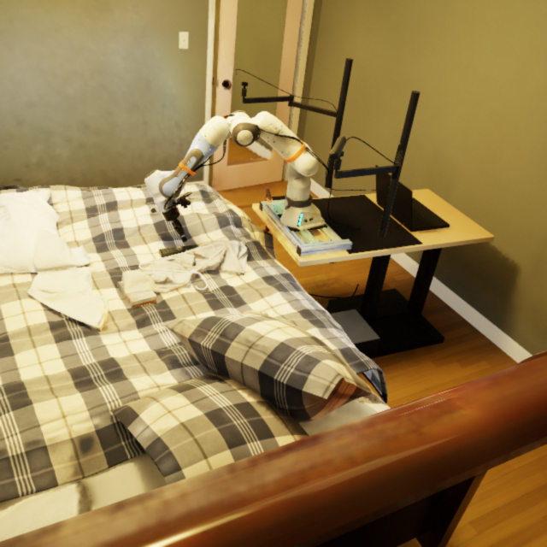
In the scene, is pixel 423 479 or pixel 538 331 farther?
pixel 538 331

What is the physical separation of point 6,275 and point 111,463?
108.9 cm

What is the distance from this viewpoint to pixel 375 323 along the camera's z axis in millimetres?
3334

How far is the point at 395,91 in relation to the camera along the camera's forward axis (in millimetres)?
3785

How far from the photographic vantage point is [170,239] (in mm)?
2750

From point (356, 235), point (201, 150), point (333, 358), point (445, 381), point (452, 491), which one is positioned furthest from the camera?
point (445, 381)

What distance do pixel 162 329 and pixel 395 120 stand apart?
8.083 ft

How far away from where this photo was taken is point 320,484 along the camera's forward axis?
0.867 m

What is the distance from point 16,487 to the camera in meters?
1.512

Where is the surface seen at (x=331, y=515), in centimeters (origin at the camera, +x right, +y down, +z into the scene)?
(8.7, 36.7, 84.1)

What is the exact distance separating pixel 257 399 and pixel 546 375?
0.867 meters

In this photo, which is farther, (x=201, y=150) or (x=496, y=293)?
(x=496, y=293)

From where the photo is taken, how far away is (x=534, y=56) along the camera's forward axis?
110.96 inches

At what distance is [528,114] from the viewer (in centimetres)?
290.3

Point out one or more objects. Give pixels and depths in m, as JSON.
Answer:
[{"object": "plaid pillow", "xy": [299, 369], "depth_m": 1.644}, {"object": "white clothes hanger", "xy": [195, 271], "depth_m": 2.479}, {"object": "crumpled cloth", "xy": [130, 283], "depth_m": 2.356}]

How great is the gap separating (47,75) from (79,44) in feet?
0.989

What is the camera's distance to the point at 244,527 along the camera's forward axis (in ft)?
2.597

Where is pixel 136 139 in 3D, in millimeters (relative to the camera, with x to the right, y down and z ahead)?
(-1042, -1016, 4221)
